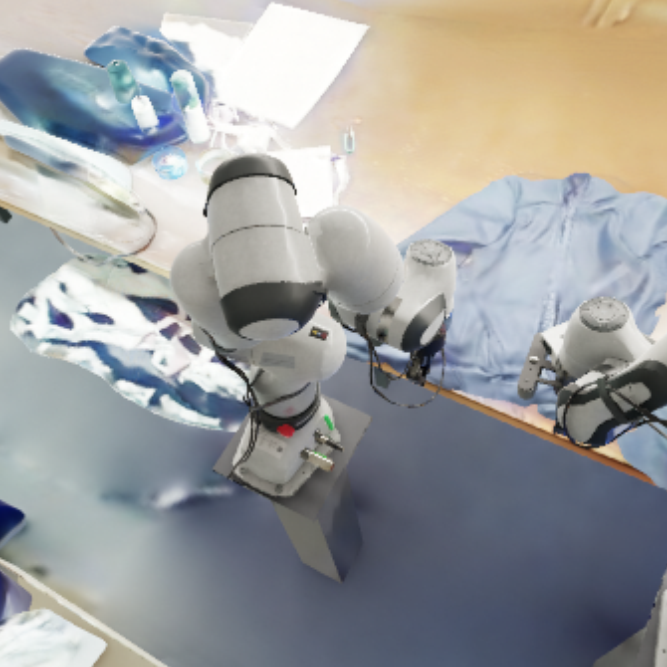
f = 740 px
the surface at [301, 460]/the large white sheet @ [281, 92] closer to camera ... surface at [301, 460]
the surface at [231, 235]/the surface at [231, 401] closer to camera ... surface at [231, 235]
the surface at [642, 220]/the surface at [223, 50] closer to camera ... surface at [642, 220]
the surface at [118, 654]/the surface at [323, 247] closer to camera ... surface at [323, 247]
